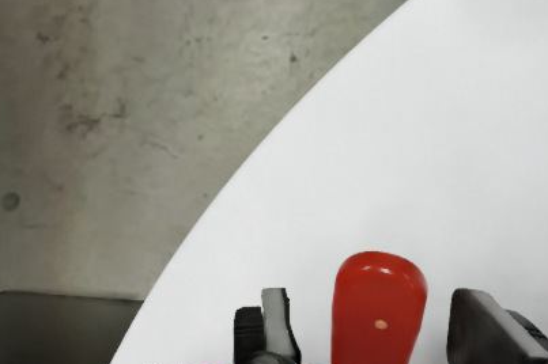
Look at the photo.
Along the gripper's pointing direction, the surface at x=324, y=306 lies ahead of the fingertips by 7.2 cm.
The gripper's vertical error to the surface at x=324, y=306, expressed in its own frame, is 2.9 cm down.
